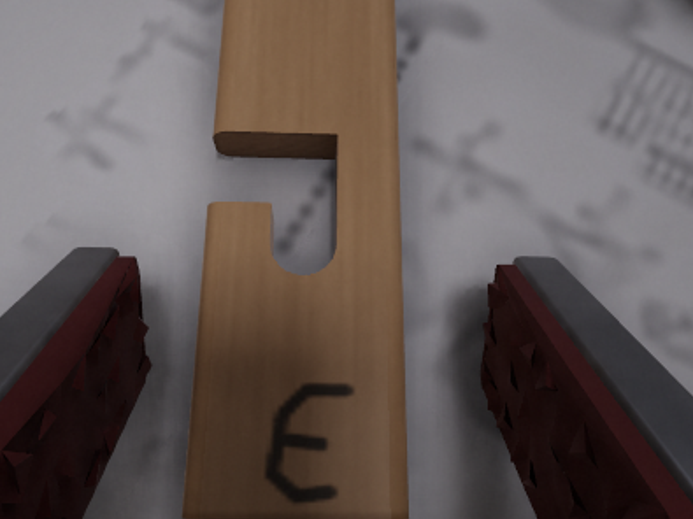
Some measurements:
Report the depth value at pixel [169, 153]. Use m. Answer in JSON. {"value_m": 0.098}
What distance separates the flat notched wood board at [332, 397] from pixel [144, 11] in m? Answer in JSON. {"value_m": 0.073}
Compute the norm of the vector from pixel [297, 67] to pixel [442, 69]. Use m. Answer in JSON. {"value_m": 0.027}
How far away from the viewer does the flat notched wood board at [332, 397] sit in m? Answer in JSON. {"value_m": 0.079}
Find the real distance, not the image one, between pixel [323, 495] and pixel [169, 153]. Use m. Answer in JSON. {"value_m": 0.056}
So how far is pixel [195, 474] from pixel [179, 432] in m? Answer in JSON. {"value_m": 0.011}
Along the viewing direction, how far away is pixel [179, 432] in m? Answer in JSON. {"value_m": 0.086}
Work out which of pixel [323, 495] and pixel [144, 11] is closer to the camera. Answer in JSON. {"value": "pixel [323, 495]"}
